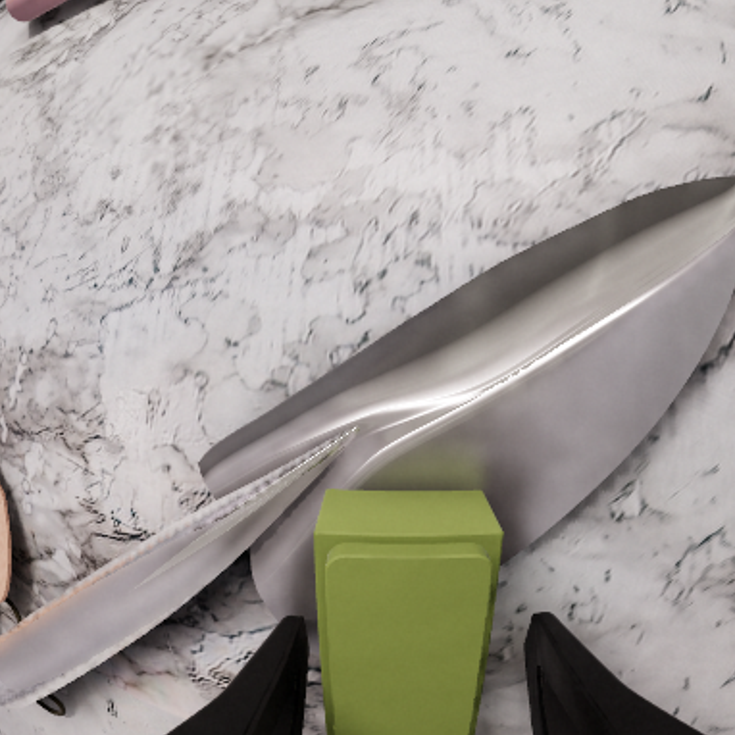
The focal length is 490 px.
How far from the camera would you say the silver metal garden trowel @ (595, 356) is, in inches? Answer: 3.6
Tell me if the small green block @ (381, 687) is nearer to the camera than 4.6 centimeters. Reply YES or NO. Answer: NO
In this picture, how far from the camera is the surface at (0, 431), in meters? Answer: 0.157
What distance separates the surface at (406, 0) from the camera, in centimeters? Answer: 12.8
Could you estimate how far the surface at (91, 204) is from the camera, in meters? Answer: 0.153
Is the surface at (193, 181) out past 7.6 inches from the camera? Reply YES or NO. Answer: NO
